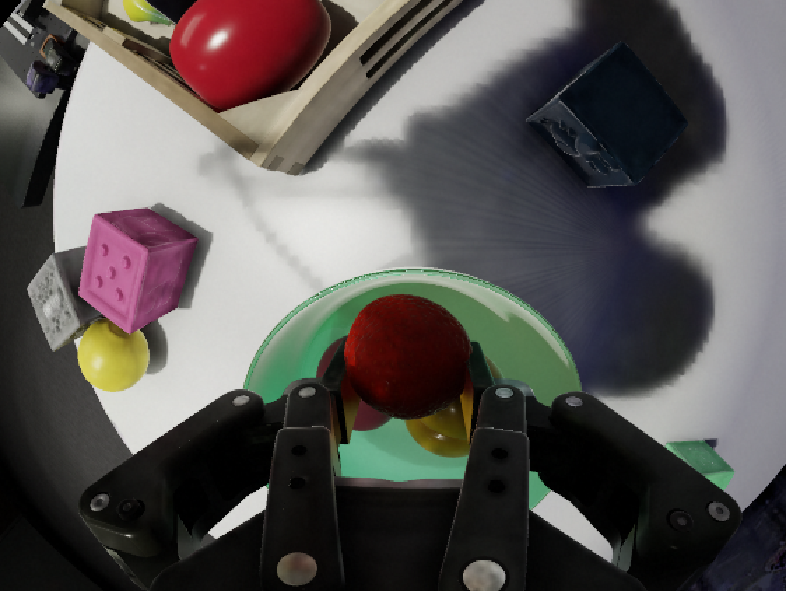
The breadth of the round fruit at (x=383, y=350) is about 1.6 inches.
The yellow fruit at (x=113, y=346) has a depth from the camera of 6.7 inches.
Of the round fruit at (x=383, y=350) and the pink block at (x=133, y=291), the one in front from the camera's view is the round fruit.
